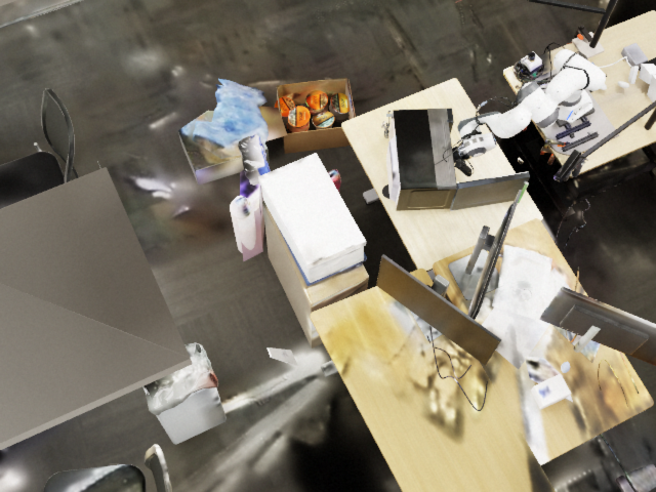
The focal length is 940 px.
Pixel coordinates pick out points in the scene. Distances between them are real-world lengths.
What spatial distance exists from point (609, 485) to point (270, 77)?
119.39 inches

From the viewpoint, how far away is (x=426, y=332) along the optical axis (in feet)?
14.100

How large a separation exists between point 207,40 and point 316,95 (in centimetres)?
86.3

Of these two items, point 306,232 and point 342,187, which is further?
point 342,187

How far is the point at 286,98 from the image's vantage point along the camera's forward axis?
5564 mm

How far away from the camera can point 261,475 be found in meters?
4.787

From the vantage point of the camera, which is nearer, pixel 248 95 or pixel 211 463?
pixel 211 463

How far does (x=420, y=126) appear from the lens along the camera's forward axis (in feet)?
14.909

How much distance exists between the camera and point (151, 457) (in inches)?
156.35

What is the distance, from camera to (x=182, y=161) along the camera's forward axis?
5499 millimetres

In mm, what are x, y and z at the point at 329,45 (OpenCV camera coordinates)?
(10, -1248, 5835)

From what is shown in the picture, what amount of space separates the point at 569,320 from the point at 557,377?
29.6cm

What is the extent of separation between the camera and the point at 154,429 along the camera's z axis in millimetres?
4872

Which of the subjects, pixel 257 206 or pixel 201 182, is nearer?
pixel 257 206

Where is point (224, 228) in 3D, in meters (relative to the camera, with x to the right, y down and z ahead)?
(-0.586, -0.102, 5.333)

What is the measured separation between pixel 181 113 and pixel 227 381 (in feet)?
5.533

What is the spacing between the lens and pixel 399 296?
4.203m
